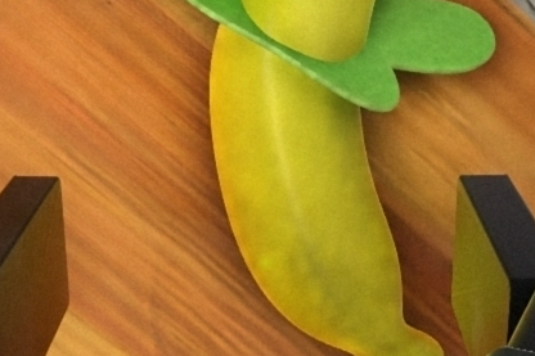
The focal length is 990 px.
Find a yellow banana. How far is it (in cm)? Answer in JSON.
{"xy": [295, 222], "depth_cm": 17.9}
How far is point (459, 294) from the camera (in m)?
0.143
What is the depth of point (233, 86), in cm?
18.2
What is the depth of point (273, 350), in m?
0.212
